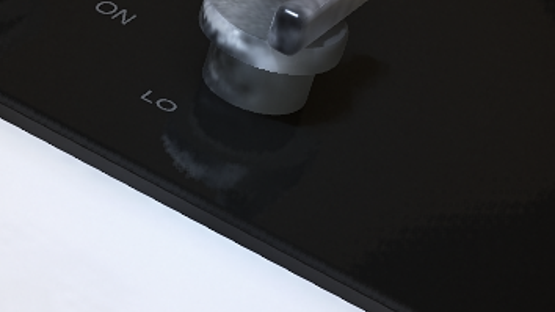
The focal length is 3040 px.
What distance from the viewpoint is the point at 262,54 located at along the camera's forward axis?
29.90 inches

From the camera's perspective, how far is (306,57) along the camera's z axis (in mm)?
762

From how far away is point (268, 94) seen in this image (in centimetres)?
77.1

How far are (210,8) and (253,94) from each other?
2.5cm

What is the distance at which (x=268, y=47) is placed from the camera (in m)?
0.759

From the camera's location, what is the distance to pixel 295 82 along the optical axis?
0.772 meters

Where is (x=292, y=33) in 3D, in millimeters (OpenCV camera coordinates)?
(4, -30, 752)

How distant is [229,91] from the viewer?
0.773m

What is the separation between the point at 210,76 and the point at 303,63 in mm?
28

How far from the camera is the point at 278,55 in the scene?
2.491 feet

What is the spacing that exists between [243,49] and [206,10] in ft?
0.053

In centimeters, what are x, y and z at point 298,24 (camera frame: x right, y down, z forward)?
(0.5, -3.3, 75.1)

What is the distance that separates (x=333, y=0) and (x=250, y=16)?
0.84 inches

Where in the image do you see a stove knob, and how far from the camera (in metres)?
(276, 30), 0.754 metres

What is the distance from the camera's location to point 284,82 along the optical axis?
770 mm
